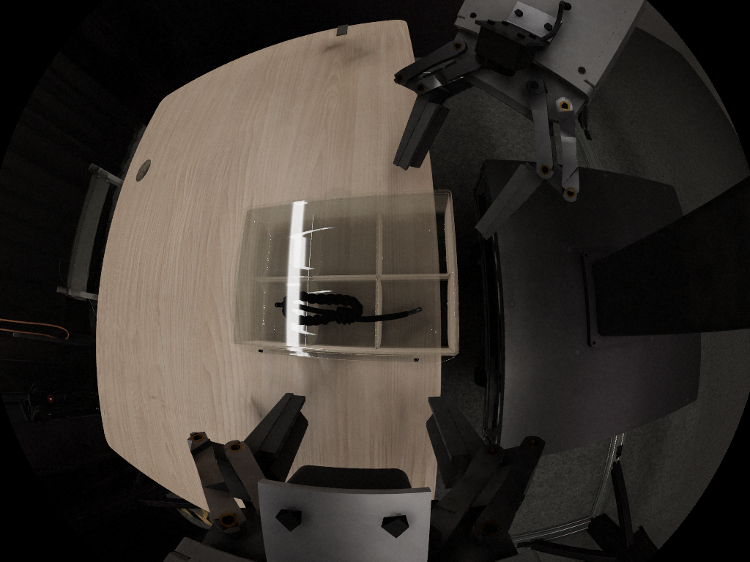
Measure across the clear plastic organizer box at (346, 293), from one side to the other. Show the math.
Real size ~ 12.9 cm
Opposite edges: (344, 359), (350, 191)
Size in pixels = sqrt((350 - 344)**2 + (359 - 191)**2) = 168 px
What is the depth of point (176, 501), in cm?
68.4
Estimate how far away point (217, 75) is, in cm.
37.3
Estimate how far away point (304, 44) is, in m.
0.34
